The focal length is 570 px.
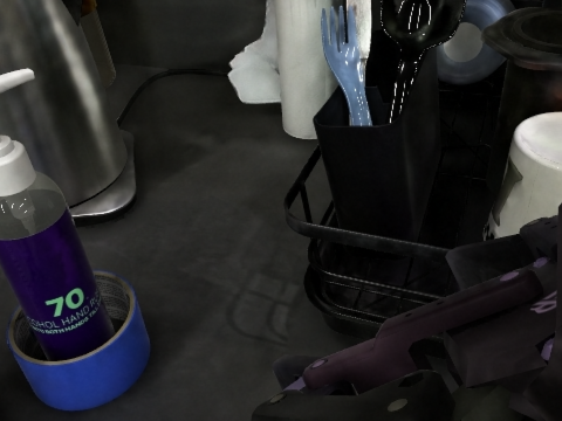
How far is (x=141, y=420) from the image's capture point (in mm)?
370

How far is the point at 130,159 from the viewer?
588mm

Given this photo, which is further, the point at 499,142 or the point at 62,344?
the point at 499,142

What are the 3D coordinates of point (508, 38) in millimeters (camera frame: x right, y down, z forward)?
(155, -117, 389)

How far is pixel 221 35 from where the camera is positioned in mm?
743

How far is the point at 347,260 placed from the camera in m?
0.450

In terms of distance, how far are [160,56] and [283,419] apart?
0.733 metres

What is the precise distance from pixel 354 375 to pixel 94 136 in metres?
0.425

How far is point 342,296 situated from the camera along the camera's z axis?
0.419m

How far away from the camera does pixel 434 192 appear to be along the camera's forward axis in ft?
1.701

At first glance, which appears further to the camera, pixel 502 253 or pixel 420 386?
pixel 502 253

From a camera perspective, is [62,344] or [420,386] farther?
[62,344]

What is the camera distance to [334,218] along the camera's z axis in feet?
1.467

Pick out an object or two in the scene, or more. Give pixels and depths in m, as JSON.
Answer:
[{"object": "purple bottle", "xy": [29, 225], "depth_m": 0.309}, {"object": "black dish rack", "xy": [377, 241], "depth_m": 0.308}]

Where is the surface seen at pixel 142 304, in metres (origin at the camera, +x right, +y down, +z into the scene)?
(-0.109, 0.074, 0.451)

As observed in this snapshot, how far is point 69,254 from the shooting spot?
33.6 centimetres

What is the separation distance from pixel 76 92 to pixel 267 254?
21.5 cm

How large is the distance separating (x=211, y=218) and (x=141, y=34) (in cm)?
37.8
